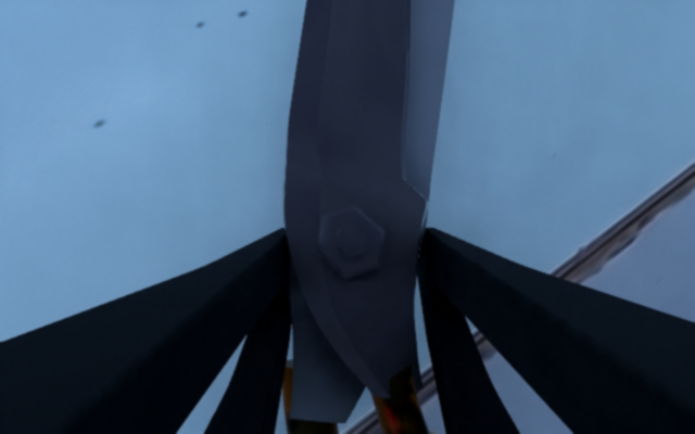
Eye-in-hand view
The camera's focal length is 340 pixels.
Q: What's the z-distance of the orange handled scissors at (330, 211) from the camera, in cm? Return JSON.
A: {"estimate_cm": 6.9}
Q: Which object, pixel (565, 366) or pixel (311, 162), has more distance to the camera? Return JSON.
A: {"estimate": "pixel (311, 162)"}
Q: How far does the orange handled scissors at (330, 211) sit from pixel (380, 297), in cm? Return JSON.
A: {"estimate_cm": 2.1}
Q: In this picture, how far from the camera is pixel (455, 322), in cm? Return JSON.
A: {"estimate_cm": 7.0}
Q: Please give distance of pixel (311, 162) from pixel (387, 204). (in cm) Return JSON.
A: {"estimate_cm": 1.8}
